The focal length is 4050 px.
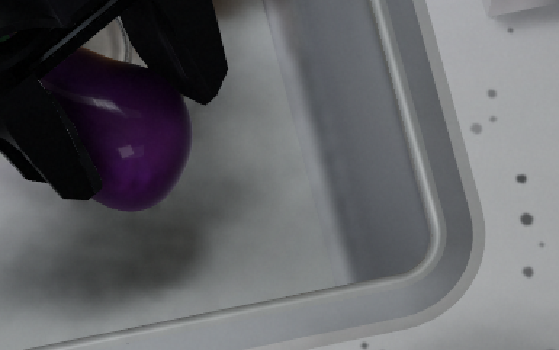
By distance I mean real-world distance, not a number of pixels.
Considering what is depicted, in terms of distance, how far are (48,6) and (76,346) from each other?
0.304 feet

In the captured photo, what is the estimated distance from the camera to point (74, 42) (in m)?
1.110

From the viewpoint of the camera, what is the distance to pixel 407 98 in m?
1.124

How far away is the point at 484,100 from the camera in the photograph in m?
1.128

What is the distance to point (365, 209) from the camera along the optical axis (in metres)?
1.166

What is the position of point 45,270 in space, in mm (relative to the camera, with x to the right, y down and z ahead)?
(-67, 28, 1169)

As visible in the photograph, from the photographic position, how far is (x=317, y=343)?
43.14 inches

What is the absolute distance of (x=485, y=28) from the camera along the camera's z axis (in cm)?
113.7

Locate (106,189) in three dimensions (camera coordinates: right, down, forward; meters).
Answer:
(-0.048, 0.004, 1.130)

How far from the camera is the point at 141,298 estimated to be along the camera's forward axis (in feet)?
3.830

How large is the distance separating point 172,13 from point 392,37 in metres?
0.064

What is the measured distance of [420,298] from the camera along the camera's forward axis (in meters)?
1.102

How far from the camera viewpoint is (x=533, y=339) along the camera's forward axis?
3.610ft

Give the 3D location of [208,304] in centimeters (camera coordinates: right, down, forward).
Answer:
(-2.1, 3.7, 116.8)

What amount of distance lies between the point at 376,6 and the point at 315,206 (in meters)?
0.075

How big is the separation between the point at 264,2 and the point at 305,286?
0.092 metres

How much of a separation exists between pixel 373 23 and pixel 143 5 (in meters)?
0.066
